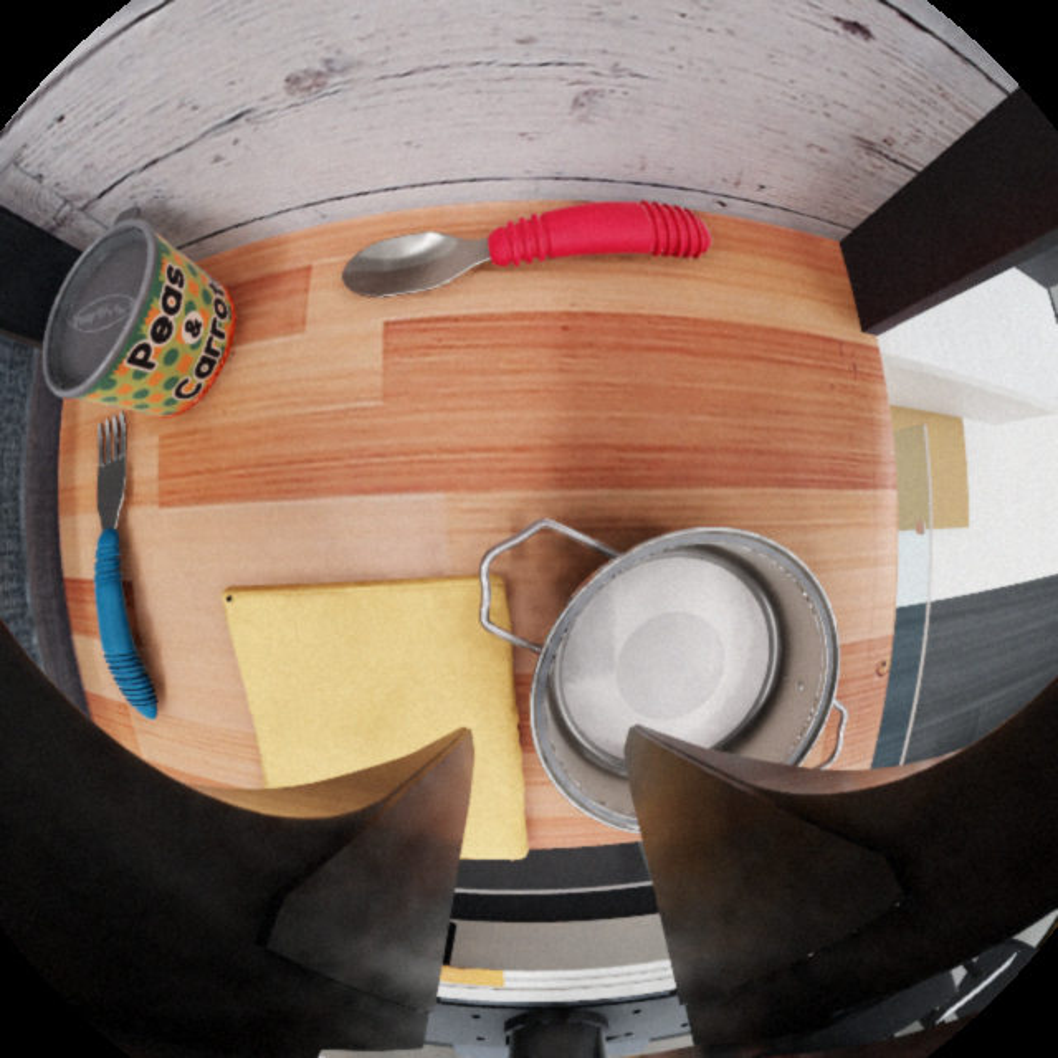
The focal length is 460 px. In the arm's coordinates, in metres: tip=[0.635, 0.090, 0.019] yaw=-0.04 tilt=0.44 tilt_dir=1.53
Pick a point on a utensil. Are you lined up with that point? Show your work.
Utensil: pixel (402, 257)
Going straight down, the gripper lands at: (545, 688)
Offset right in the picture ≈ -0.052 m
Offset up in the picture ≈ 0.156 m
Picture right, in the arm's axes = (cos(yaw), sin(yaw)) = (cos(-0.04), sin(-0.04)) = (0.999, -0.040)
Picture up, in the arm's axes = (-sin(yaw), cos(yaw)) = (0.040, 0.999)
Move = offset right × picture right + offset up × picture up = -0.052 × (0.999, -0.040) + 0.156 × (0.040, 0.999) = (-0.046, 0.158) m
New position = tip + move = (0.635, 0.090) + (-0.046, 0.158) = (0.589, 0.248) m
Distance to move = √((-0.046)² + 0.158²) = 0.165 m
Lined up (within 0.02 m)? 0.165 ≥ 0.02, so no
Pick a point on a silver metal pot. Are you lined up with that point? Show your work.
Silver metal pot: pixel (696, 604)
Going straight down, the gripper lands at: (545, 688)
Offset right in the picture ≈ 0.053 m
Offset up in the picture ≈ 0.027 m
Picture right, in the arm's axes = (cos(yaw), sin(yaw)) = (cos(-0.04), sin(-0.04)) = (0.999, -0.040)
Picture up, in the arm's axes = (-sin(yaw), cos(yaw)) = (0.040, 0.999)
Move = offset right × picture right + offset up × picture up = 0.053 × (0.999, -0.040) + 0.027 × (0.040, 0.999) = (0.054, 0.025) m
New position = tip + move = (0.635, 0.090) + (0.054, 0.025) = (0.689, 0.115) m
Distance to move = √(0.054² + 0.025²) = 0.060 m
Lined up (within 0.02 m)? 0.060 ≥ 0.02, so no
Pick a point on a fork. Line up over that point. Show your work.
Fork: pixel (138, 688)
Going straight down, the gripper lands at: (545, 688)
Offset right in the picture ≈ -0.178 m
Offset up in the picture ≈ -0.017 m
Picture right, in the arm's axes = (cos(yaw), sin(yaw)) = (cos(-0.04), sin(-0.04)) = (0.999, -0.040)
Picture up, in the arm's axes = (-sin(yaw), cos(yaw)) = (0.040, 0.999)
Move = offset right × picture right + offset up × picture up = -0.178 × (0.999, -0.040) + (-0.017) × (0.040, 0.999) = (-0.179, -0.010) m
New position = tip + move = (0.635, 0.090) + (-0.179, -0.010) = (0.456, 0.080) m
Distance to move = √((-0.179)² + (-0.010)²) = 0.179 m
Lined up already (within 0.02 m)? 0.179 ≥ 0.02, so no
